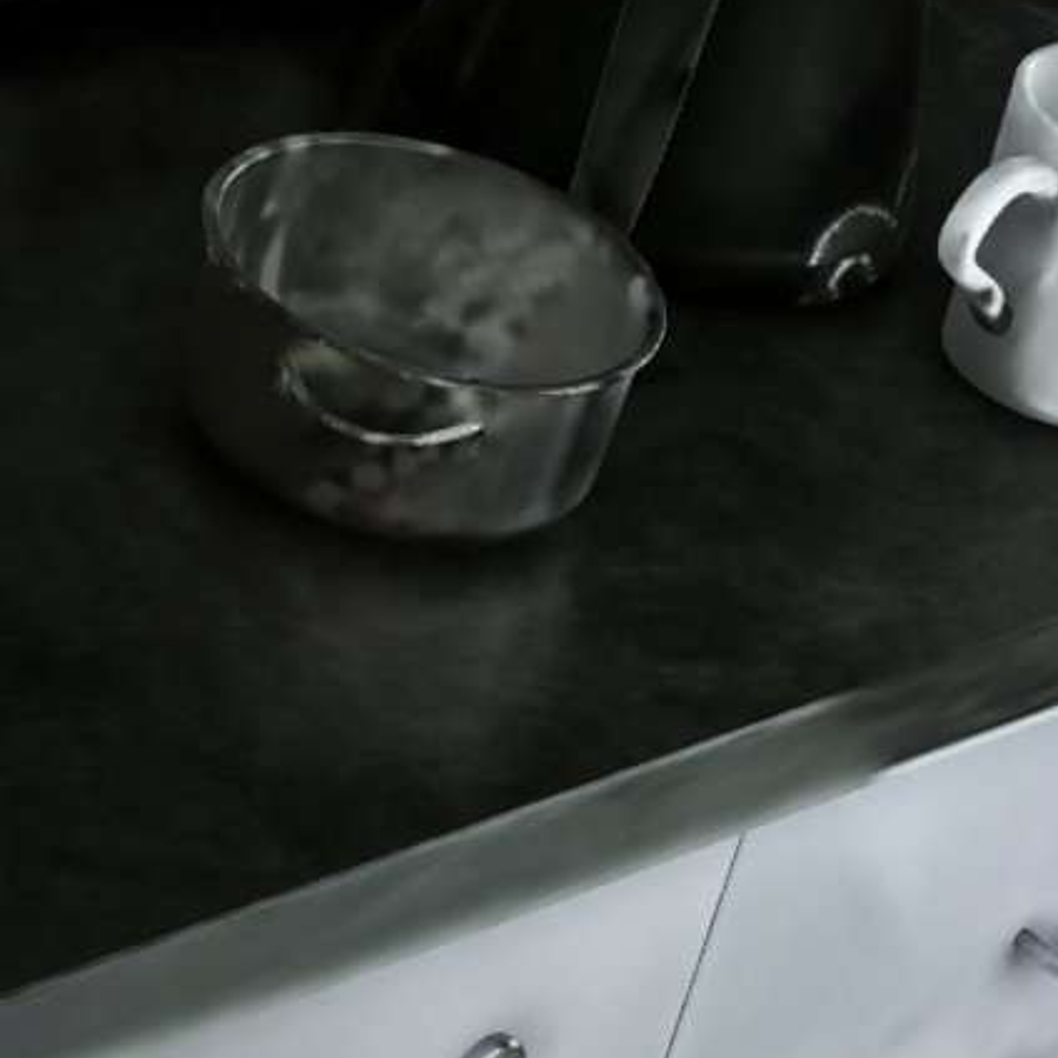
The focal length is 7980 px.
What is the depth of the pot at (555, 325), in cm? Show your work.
True size ≈ 11.1 cm
Edge pixels: (202, 271), (620, 411)
Apparent size = √((620 - 202)² + (411 - 271)²) = 441 px
Distance = focal length · true size / apparent size = 7980 · 11.1 / 441 = 200.9 cm
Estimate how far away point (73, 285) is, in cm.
208.0
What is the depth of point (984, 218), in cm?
213.0
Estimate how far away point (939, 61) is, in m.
2.342
